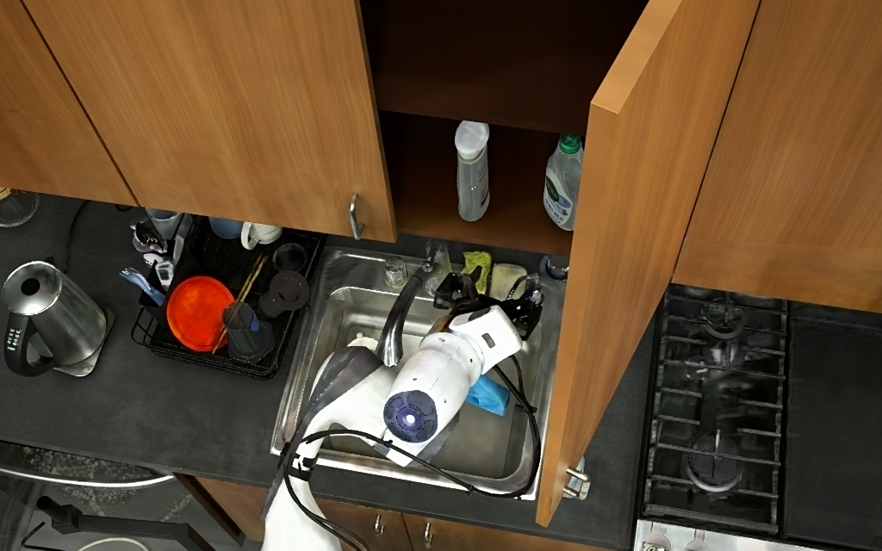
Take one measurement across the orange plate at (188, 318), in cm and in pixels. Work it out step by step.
Physical size ≈ 15.4 cm
Edges: (182, 343), (214, 279)
Size in pixels = √((214 − 182)² + (343 − 279)²) = 72 px
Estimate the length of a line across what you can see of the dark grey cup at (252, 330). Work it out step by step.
Physical size ≈ 9.7 cm
Edges: (225, 336), (271, 327)
Size in pixels = √((271 − 225)² + (336 − 327)²) = 47 px
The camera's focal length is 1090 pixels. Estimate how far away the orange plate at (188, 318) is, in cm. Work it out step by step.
Distance from the camera = focal length × physical size / size in pixels = 1090 × 15.4 / 72 = 233.1 cm
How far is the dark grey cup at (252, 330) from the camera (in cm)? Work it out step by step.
Distance from the camera = focal length × physical size / size in pixels = 1090 × 9.7 / 47 = 225.0 cm
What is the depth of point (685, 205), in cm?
141.7
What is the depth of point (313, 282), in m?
2.377
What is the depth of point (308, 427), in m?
1.395
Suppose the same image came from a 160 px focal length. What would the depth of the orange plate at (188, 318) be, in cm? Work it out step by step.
Distance from the camera = focal length × physical size / size in pixels = 160 × 15.4 / 72 = 34.2 cm
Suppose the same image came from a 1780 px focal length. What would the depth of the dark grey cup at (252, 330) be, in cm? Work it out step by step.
Distance from the camera = focal length × physical size / size in pixels = 1780 × 9.7 / 47 = 367.4 cm
